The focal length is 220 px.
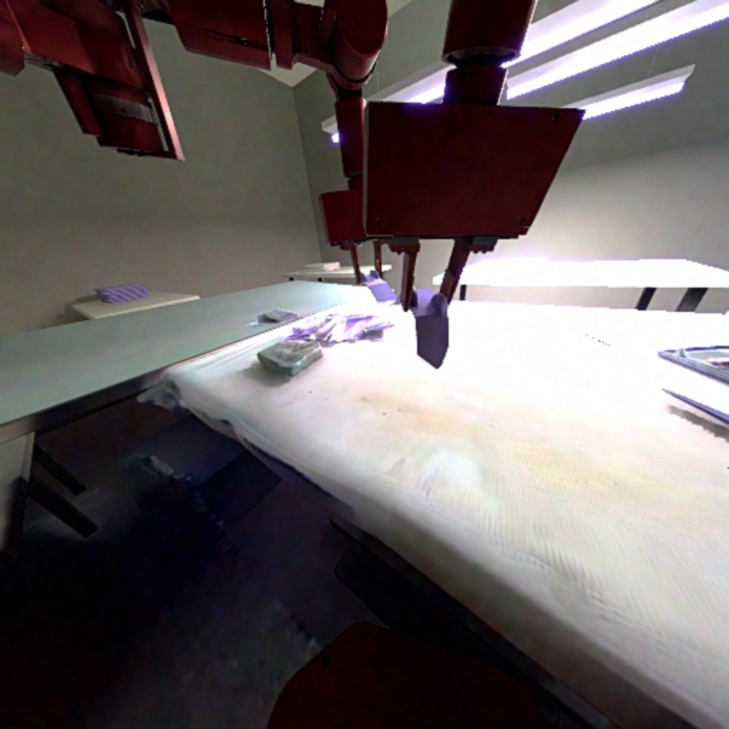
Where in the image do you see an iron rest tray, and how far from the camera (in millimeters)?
(712,355), 357 millimeters

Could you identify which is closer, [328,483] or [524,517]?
[524,517]

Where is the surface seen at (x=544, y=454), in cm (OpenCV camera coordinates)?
(18.8, 9.4, 23.4)

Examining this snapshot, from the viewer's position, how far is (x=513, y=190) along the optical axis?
0.172m

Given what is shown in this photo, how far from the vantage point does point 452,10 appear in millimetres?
126

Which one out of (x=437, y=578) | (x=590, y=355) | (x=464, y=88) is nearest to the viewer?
(x=464, y=88)

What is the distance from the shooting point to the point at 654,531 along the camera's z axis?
169 millimetres

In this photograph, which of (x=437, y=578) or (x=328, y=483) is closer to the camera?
(x=437, y=578)

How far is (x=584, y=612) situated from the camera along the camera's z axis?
13.8 cm

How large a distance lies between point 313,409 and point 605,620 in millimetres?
311

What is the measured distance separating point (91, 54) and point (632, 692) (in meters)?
0.645

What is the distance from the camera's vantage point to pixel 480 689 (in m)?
0.417

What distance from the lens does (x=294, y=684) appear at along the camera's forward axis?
442 millimetres

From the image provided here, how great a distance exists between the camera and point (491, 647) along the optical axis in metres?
0.578

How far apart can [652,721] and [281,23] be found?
2.048 feet

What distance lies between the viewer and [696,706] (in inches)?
4.34

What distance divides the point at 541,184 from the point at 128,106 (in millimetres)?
437

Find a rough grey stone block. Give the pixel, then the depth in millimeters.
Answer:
(275, 358), 450 millimeters

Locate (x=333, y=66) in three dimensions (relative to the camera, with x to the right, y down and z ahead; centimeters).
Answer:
(-3.9, -38.0, 28.6)
